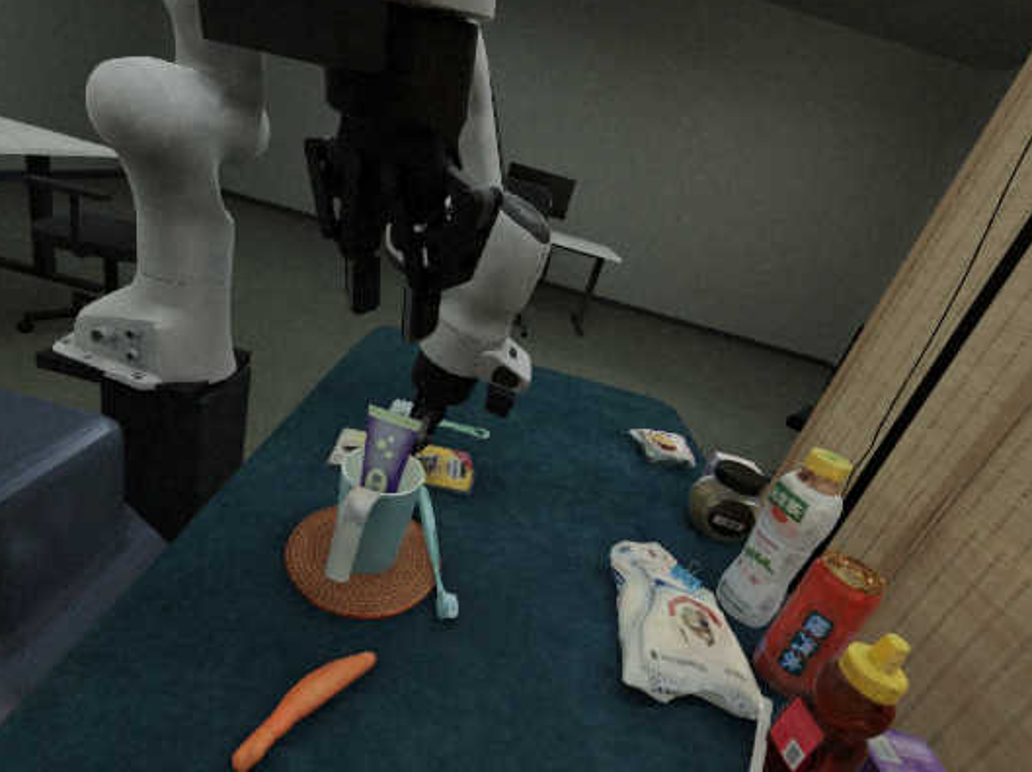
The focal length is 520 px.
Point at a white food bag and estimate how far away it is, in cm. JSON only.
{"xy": [670, 648], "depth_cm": 47.6}
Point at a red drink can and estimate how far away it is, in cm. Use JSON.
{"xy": [820, 620], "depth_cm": 47.8}
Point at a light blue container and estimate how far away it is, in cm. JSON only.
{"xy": [369, 552], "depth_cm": 49.2}
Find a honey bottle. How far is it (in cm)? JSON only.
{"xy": [845, 728], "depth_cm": 39.0}
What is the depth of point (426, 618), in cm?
48.7
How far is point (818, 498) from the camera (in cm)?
53.2
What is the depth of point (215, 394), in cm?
74.0
